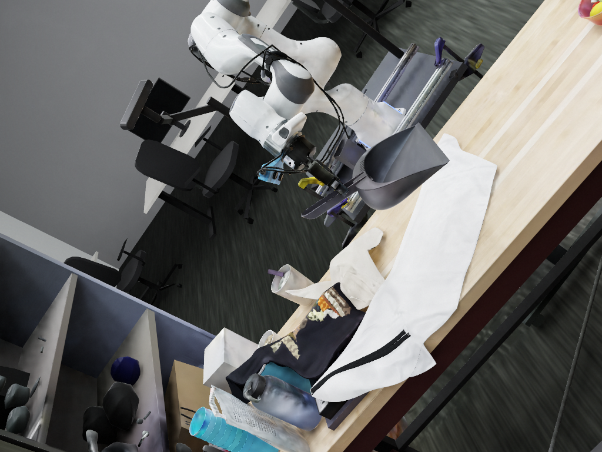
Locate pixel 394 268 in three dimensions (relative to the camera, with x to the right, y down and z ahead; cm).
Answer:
(25.3, 11.4, 183.0)

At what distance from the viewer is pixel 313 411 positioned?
1743 millimetres

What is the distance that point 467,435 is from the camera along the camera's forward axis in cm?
270.4

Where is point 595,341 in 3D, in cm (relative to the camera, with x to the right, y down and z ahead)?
(106.1, 41.4, 242.2)

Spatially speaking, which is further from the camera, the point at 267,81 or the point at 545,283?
the point at 545,283

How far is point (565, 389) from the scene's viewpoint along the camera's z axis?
2.370m

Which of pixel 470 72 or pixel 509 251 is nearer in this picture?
pixel 509 251

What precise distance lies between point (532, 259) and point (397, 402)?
477 mm

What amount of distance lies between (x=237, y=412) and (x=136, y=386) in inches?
39.87

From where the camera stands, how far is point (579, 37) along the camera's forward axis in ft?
5.469

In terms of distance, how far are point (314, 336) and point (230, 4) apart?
36.29 inches

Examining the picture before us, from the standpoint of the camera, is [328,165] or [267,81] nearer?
[267,81]

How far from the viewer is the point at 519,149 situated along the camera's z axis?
1644mm

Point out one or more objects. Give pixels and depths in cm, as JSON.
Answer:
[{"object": "white cloth", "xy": [428, 303], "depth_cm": 161.2}, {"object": "water bottle", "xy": [280, 396], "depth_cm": 170.1}, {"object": "beige cloth", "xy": [360, 278], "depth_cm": 184.6}, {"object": "grey dustpan", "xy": [377, 168], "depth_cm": 166.3}, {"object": "black patterned cloth", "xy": [324, 329], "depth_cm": 179.6}]

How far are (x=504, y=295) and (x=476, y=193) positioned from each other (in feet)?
0.883

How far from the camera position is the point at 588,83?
155.4cm

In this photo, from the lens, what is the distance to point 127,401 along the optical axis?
2.427 meters

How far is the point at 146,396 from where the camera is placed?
2467 millimetres
